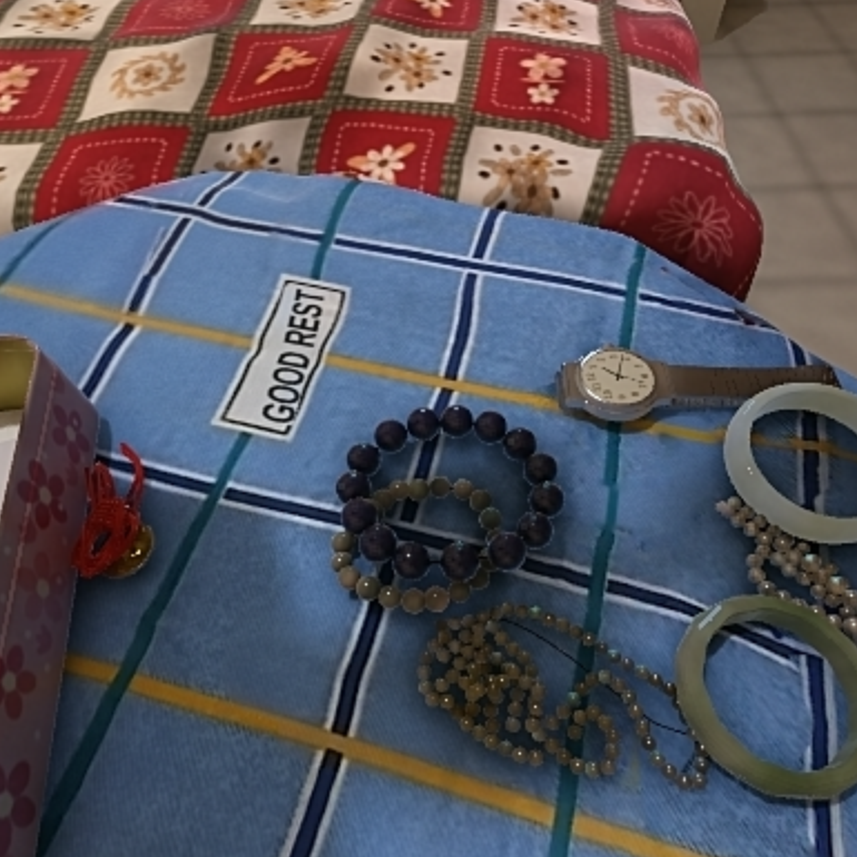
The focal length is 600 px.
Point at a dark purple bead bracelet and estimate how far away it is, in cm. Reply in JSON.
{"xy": [533, 535], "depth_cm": 22.2}
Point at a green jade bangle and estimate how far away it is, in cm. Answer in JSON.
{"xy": [802, 622], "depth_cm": 20.7}
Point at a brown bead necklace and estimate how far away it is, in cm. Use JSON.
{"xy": [517, 695], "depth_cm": 20.1}
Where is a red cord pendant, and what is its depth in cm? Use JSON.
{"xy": [127, 526], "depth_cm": 23.6}
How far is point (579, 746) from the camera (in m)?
0.198
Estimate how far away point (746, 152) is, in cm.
142.7
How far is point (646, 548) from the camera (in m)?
0.234
